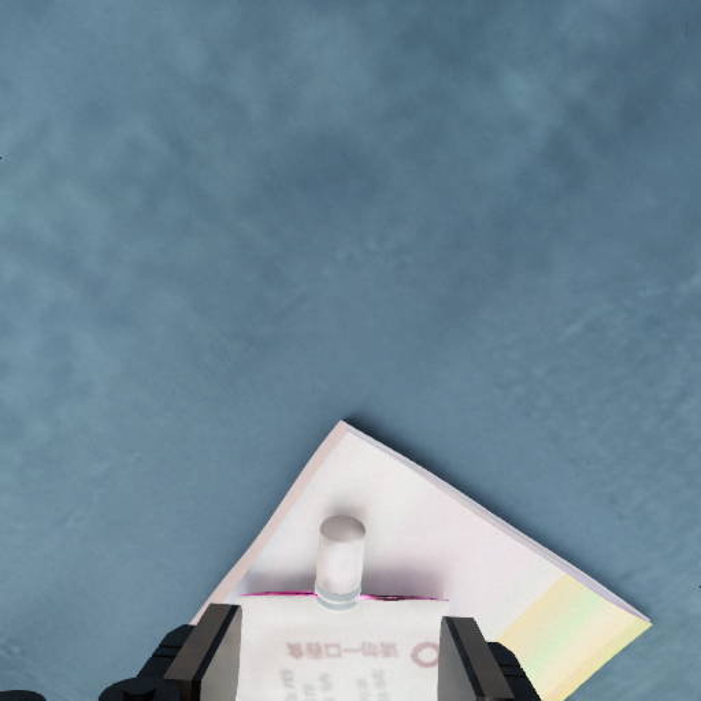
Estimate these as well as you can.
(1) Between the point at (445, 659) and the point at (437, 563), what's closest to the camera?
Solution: the point at (445, 659)
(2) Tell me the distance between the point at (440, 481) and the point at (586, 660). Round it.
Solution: 11 centimeters
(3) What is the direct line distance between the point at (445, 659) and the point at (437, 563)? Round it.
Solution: 11 centimeters
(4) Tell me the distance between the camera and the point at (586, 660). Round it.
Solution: 26 centimeters
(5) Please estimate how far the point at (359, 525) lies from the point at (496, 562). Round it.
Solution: 6 centimeters
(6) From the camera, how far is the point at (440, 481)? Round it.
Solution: 23 centimeters
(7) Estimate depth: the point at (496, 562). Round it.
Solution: 24 centimeters
